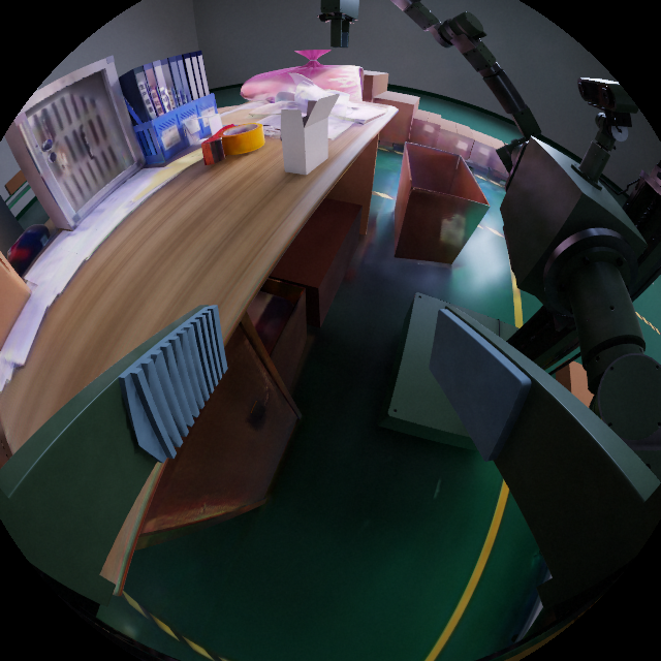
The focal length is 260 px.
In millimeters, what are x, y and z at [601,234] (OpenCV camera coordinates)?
(331, -117, 180)

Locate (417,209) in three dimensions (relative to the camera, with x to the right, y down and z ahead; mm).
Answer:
(407, -566, 1087)

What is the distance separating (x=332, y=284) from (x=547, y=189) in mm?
944

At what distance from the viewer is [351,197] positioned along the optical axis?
1.342m

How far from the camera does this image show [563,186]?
225 millimetres

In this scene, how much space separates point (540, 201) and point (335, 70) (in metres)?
1.179

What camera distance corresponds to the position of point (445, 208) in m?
1.037

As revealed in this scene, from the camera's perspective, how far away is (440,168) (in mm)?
1364

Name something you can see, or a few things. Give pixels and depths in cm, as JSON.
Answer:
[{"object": "small white carton", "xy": [294, 129], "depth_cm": 35.4}, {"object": "brown cardboard box", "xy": [449, 223], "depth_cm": 112.5}, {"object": "red tape dispenser", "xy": [252, 132], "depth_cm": 46.8}]

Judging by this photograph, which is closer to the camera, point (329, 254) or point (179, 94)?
point (179, 94)

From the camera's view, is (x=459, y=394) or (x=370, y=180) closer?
(x=459, y=394)

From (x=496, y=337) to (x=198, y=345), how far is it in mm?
81

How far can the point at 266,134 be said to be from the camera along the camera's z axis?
0.571 m

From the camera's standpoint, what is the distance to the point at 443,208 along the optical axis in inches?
40.97

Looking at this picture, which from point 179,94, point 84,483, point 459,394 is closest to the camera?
point 84,483

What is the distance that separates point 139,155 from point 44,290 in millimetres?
481

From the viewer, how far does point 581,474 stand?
0.074 feet

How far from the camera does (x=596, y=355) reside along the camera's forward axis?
0.589 feet
